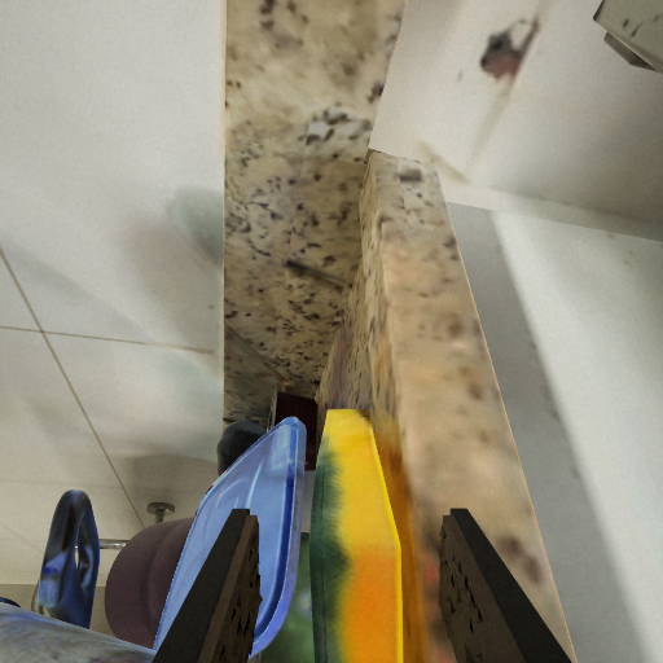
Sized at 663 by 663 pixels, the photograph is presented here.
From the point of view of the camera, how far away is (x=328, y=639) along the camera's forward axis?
4.01 inches

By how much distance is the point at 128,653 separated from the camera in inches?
6.33

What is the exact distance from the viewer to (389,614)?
0.329 feet

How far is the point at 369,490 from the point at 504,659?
0.202 feet

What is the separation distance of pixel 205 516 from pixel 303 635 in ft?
0.375

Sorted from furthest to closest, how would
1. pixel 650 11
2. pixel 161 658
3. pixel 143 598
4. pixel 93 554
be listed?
pixel 143 598, pixel 93 554, pixel 650 11, pixel 161 658

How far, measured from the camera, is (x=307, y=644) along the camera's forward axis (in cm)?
27.5

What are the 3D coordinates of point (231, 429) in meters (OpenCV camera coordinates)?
(-0.120, 0.117, 0.510)

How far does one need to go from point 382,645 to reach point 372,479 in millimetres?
41

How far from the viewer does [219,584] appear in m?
0.077

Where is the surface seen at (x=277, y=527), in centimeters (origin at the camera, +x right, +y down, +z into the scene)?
(-3.1, 11.2, 24.3)

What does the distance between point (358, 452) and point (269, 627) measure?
0.119 metres

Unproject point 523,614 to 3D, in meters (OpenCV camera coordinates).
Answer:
(0.032, 0.047, 0.070)

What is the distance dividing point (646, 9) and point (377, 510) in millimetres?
187

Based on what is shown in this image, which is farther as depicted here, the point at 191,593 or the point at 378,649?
the point at 378,649

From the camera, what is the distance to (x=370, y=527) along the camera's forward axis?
0.106 m

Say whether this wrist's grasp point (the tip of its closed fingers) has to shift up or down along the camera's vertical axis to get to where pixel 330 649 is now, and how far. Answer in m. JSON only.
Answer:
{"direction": "down", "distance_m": 0.021}

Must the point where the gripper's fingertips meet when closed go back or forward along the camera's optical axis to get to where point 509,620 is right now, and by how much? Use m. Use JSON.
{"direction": "back", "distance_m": 0.034}

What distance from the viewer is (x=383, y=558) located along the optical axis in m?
0.099

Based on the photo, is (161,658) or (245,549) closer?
(161,658)

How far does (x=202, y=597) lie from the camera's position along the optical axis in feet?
0.242

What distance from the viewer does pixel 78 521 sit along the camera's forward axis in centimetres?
20.6

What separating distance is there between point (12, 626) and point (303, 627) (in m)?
0.180

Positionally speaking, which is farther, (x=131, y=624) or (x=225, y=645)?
(x=131, y=624)

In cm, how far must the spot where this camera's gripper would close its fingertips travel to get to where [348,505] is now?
1.5

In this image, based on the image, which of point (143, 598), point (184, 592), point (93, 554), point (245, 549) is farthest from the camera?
point (143, 598)

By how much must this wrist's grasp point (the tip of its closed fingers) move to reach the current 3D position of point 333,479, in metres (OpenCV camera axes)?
(-0.004, -0.010, 0.028)
